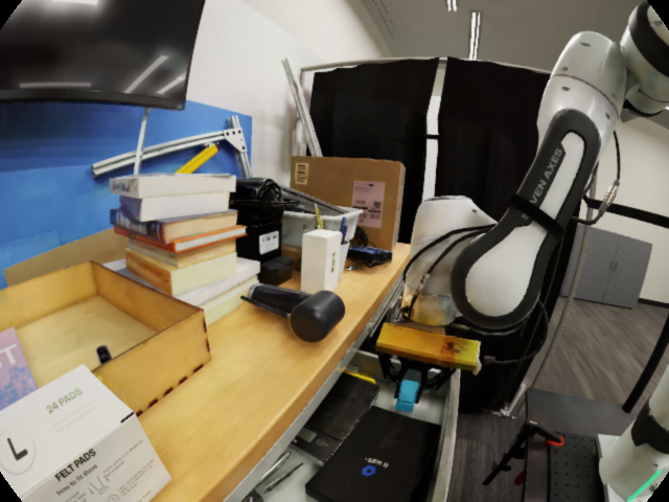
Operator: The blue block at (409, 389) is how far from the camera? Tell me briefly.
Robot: About 44.2 centimetres from the camera.
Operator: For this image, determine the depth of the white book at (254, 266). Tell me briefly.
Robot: 54.0 centimetres from the camera.
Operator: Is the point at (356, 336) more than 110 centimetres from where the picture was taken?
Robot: Nope.
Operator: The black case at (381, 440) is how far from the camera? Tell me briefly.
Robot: 33.9 centimetres from the camera.
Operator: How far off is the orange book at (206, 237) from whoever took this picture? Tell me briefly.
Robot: 39.5 centimetres or so.
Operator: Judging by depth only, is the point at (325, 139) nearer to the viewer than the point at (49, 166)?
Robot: Nope.
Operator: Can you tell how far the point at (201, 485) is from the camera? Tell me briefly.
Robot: About 15.1 centimetres.
